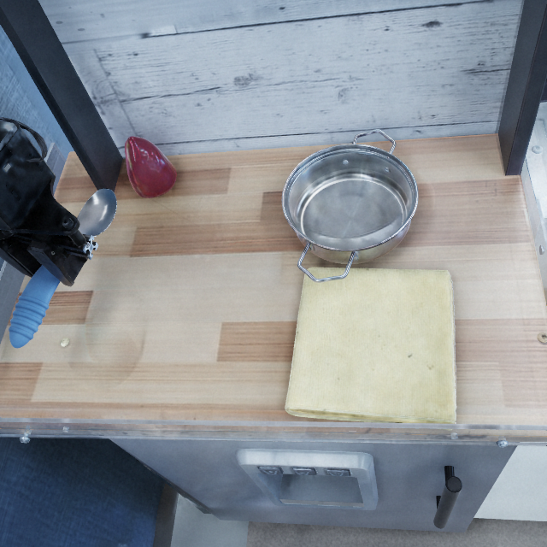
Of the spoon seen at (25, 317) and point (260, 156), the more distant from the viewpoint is point (260, 156).
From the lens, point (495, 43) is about three hundred ninety-four millimetres away.
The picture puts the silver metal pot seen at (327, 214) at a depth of four hundred forty-seven millimetres.
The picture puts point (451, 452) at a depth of four hundred forty-seven millimetres.
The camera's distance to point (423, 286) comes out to three hundred ninety-one millimetres.
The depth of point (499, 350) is three hundred sixty-six millimetres.
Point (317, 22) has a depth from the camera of three hundred ninety-two millimetres.
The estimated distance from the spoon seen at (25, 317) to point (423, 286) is two hundred sixty-four millimetres.
